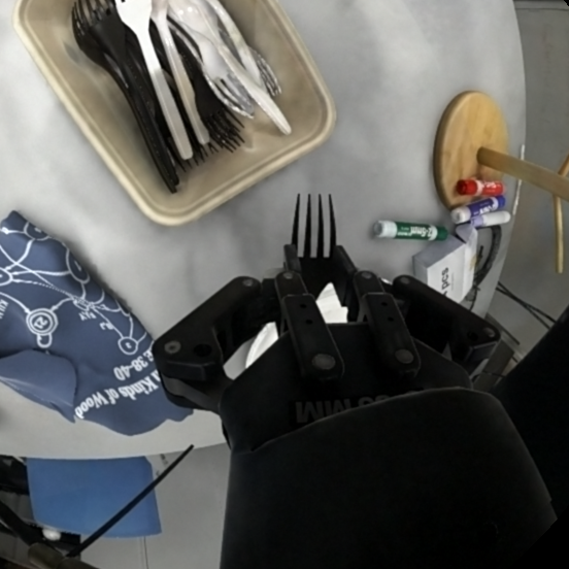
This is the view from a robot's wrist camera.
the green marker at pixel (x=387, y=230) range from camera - 28.0 centimetres
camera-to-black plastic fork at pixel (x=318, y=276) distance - 17.6 centimetres
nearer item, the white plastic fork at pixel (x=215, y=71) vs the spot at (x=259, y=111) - the white plastic fork at pixel (x=215, y=71)
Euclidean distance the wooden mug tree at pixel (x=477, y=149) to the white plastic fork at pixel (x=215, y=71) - 31.4 centimetres
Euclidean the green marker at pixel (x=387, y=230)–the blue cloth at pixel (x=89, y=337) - 33.9 centimetres
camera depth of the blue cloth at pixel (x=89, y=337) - 24.7 centimetres
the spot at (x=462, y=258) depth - 33.4 centimetres
